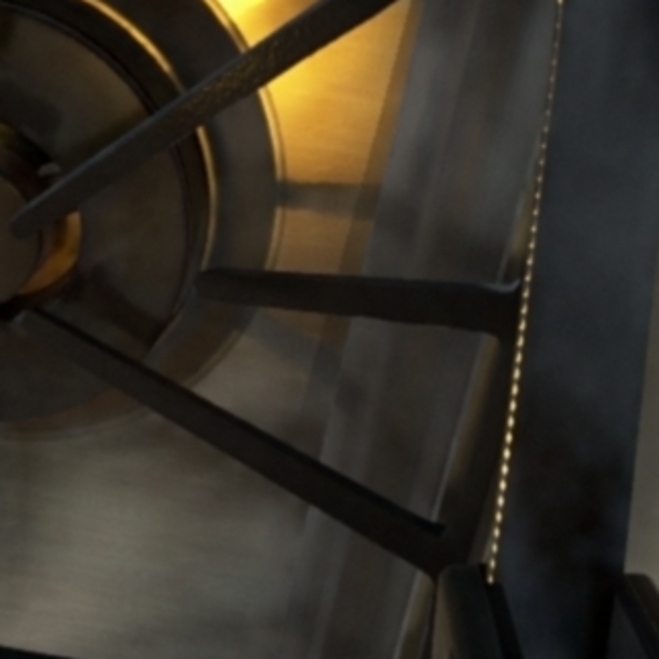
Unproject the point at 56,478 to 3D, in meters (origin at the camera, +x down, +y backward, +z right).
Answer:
(0.048, -0.432, -0.088)

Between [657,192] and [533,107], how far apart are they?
21.4 cm

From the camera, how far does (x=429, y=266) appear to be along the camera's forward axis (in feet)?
1.25

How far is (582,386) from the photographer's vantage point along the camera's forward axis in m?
0.15

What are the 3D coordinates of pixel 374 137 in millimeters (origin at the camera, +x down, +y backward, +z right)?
(-54, -394, 13)

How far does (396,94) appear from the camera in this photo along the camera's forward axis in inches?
15.35

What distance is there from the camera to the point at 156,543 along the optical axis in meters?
0.44

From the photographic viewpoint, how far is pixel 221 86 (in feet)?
1.03

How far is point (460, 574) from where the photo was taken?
0.521 feet

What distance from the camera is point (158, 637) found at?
0.45 metres

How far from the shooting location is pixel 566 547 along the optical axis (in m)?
0.15

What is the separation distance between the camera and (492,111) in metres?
0.36

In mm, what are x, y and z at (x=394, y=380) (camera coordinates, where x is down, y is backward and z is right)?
(15, -396, 19)
